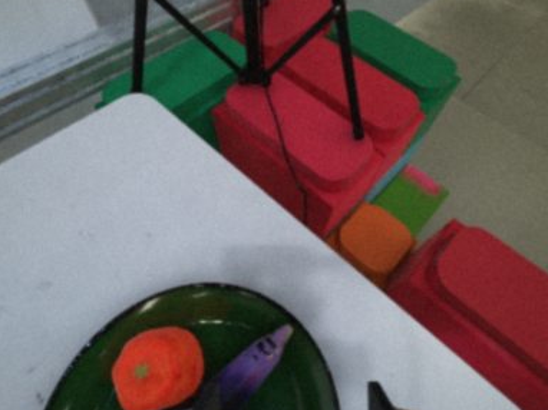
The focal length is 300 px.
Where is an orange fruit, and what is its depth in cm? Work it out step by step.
Position in the image: (164, 359)
Edges: (147, 331), (169, 406)
Span in pixels = sqrt((169 - 147)**2 + (406 - 331)**2) = 78 px
Real span ~ 5.9 cm
Distance = focal length * real span / span in pixels = 300 * 5.9 / 78 = 22.7 cm
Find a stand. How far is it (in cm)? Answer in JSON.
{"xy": [251, 75], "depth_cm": 53.1}
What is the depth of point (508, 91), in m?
1.31
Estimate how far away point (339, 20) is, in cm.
37.8
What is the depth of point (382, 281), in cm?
59.6
